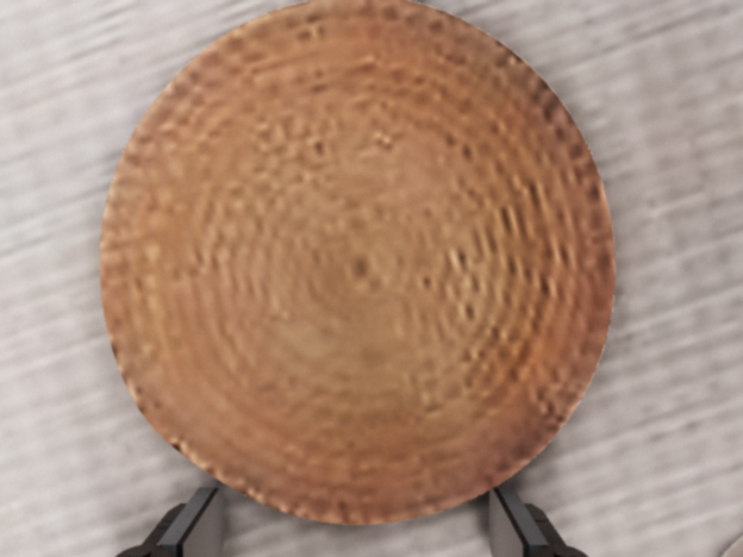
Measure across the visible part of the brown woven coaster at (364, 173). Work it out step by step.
Physical size ~ 15.6 cm
Edge pixels: (100, 262), (615, 262)
Size in pixels = 615 - 100 = 515 px
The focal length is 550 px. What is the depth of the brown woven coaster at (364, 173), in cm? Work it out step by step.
Distance from the camera = focal length * physical size / size in pixels = 550 * 15.6 / 515 = 16.7 cm
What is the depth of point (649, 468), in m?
0.175
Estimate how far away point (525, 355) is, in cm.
16.7
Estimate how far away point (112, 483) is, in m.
0.176
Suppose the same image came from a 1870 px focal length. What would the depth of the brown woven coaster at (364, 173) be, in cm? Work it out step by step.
Distance from the camera = focal length * physical size / size in pixels = 1870 * 15.6 / 515 = 56.6 cm
